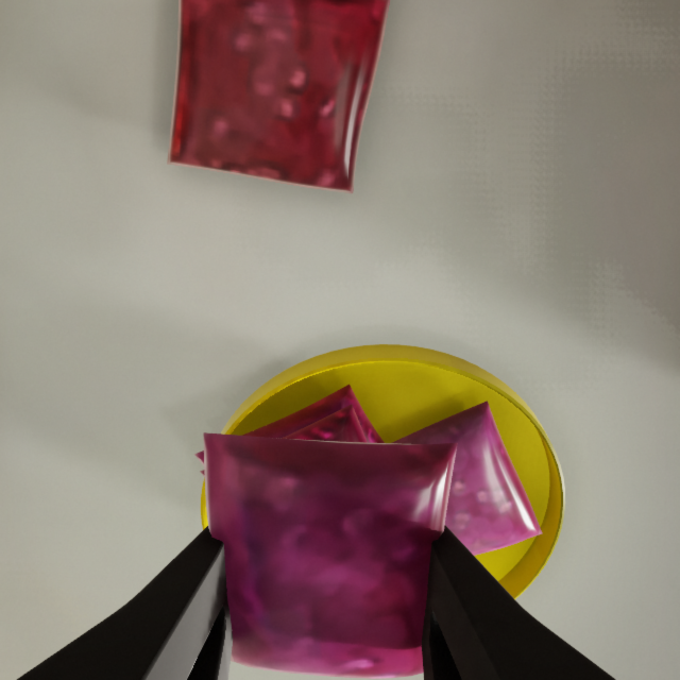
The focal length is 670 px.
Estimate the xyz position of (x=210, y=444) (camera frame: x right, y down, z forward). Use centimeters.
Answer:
(-1.9, 1.5, 9.8)

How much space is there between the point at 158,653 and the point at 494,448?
5.76 inches

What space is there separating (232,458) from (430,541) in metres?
0.032

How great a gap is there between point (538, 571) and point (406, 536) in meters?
0.142

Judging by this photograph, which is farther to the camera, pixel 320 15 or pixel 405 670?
pixel 320 15

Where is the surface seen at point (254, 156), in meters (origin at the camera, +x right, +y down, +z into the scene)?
(-0.021, -0.045, 0.164)

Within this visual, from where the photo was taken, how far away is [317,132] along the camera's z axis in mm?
160

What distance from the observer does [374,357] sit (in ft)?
0.618

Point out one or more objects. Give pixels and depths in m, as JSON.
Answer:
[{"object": "magenta packet", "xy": [287, 560], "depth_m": 0.098}]

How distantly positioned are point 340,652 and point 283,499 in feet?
0.102

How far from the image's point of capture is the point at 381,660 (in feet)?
0.362

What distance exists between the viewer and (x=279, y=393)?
20.3 centimetres

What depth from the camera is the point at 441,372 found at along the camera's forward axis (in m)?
0.200

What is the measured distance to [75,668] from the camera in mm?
65

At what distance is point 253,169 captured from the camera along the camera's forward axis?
16.7 centimetres

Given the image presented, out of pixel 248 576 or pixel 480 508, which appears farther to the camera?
pixel 480 508

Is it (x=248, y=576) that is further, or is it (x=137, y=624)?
(x=248, y=576)

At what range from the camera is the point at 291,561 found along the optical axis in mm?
98
